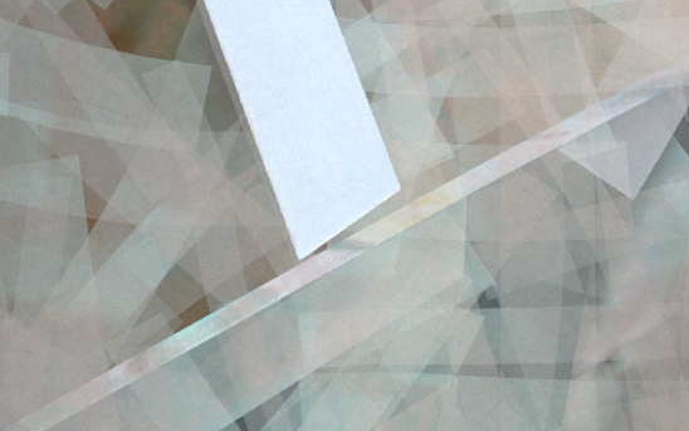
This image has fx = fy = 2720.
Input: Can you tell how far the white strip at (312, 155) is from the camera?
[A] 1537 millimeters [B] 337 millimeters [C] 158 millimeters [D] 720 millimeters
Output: [D] 720 millimeters
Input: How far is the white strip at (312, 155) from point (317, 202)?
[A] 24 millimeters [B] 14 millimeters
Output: [B] 14 millimeters
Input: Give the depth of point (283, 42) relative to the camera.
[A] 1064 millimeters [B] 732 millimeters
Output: [B] 732 millimeters
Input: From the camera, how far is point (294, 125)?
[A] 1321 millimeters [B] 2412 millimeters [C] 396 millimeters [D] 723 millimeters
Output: [D] 723 millimeters
